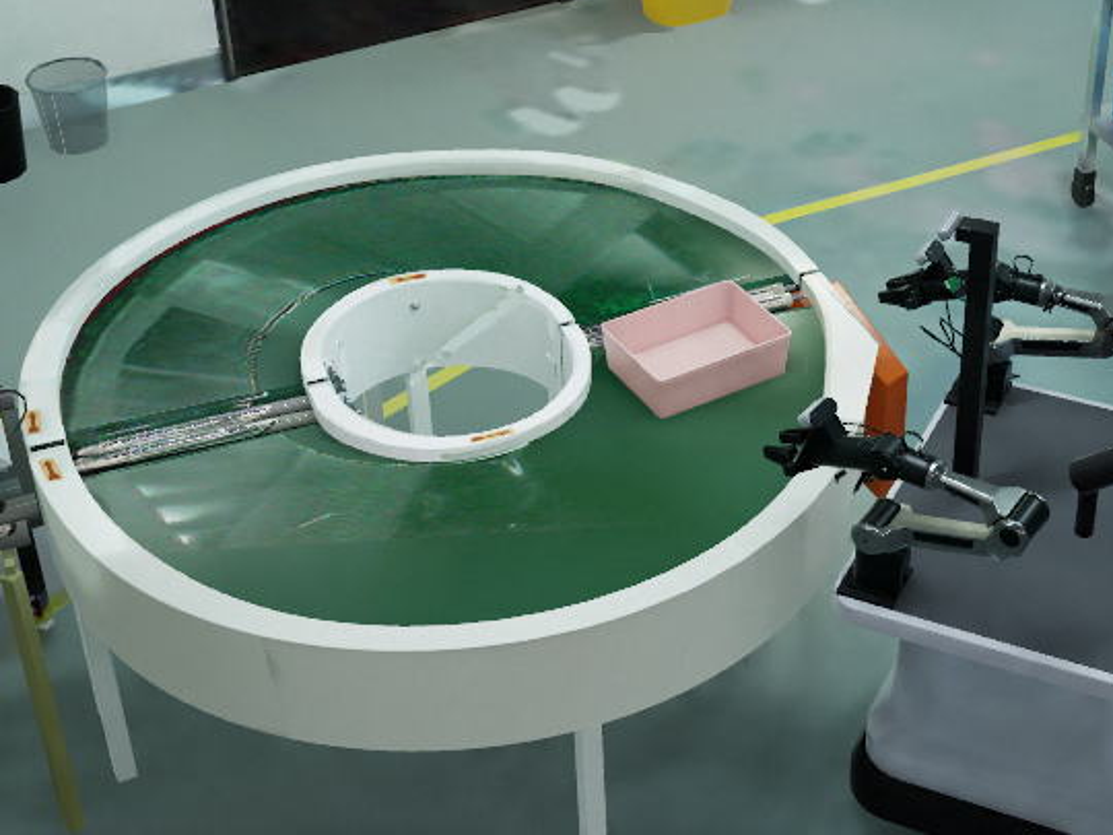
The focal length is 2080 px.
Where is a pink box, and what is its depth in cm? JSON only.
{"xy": [712, 351], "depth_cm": 419.4}
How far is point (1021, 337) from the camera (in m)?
3.995
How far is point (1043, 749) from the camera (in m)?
3.828
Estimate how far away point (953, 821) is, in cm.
394.5
